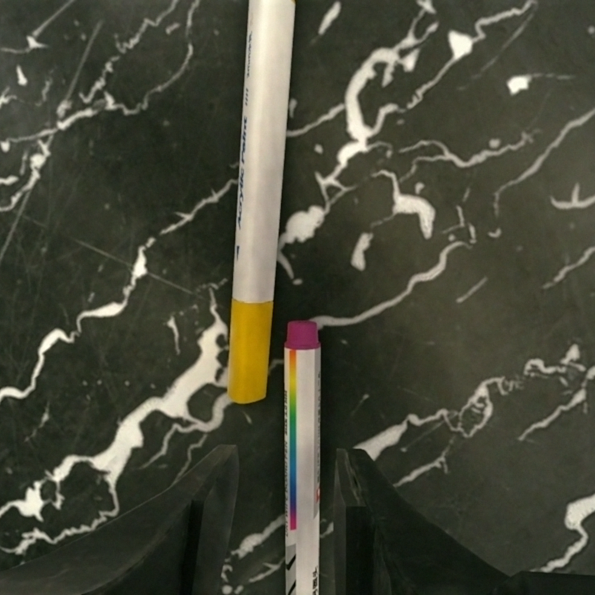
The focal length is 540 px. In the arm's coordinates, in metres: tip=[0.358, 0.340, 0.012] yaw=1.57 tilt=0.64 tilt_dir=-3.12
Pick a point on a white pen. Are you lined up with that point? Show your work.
White pen: pixel (306, 366)
Spot straight below the gripper: (298, 407)
Gap right in the image ≈ 0.002 m
Gap up in the image ≈ 0.012 m
Image right, in the arm's axes = (cos(yaw), sin(yaw)) = (cos(1.57), sin(1.57)) = (0.001, 1.000)
Image up, in the arm's axes = (-sin(yaw), cos(yaw)) = (-1.000, 0.001)
Move = gap right * image right + gap up * image up = 0.002 * (0.001, 1.000) + 0.012 * (-1.000, 0.001) = (-0.012, 0.002) m
Target = tip + move = (0.358, 0.340) + (-0.012, 0.002) = (0.346, 0.342) m
Length of the move = sqrt((-0.012)^2 + 0.002^2) = 0.012 m
Lined up (within 0.02 m)? 0.012 < 0.02, so yes
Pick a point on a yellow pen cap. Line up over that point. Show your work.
Yellow pen cap: pixel (242, 364)
Spot straight below the gripper: (298, 407)
Gap right in the image ≈ -0.016 m
Gap up in the image ≈ 0.012 m
Image right, in the arm's axes = (cos(yaw), sin(yaw)) = (cos(1.57), sin(1.57)) = (0.001, 1.000)
Image up, in the arm's axes = (-sin(yaw), cos(yaw)) = (-1.000, 0.001)
Move = gap right * image right + gap up * image up = -0.016 * (0.001, 1.000) + 0.012 * (-1.000, 0.001) = (-0.012, -0.016) m
Target = tip + move = (0.358, 0.340) + (-0.012, -0.016) = (0.346, 0.324) m
Length of the move = sqrt((-0.012)^2 + (-0.016)^2) = 0.02000 m
Already lined up (within 0.02 m)? 0.02000 >= 0.02, so no
